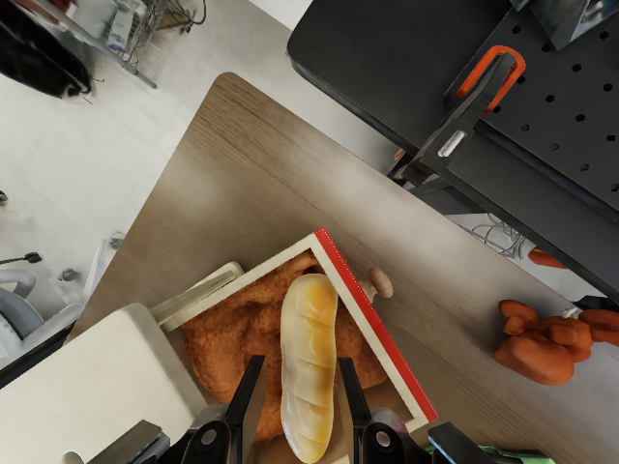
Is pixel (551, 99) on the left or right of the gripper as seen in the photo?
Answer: Right
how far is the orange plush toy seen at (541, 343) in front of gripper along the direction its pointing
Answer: 0.033 metres
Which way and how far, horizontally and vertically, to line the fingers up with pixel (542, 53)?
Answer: Right 0.174 metres, then up 0.207 metres
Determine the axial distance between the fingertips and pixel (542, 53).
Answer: 0.033 metres
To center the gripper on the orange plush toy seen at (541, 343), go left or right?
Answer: Right
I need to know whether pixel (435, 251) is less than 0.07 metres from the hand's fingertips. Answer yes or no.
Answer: No
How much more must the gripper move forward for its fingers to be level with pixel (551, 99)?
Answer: 0.036 metres
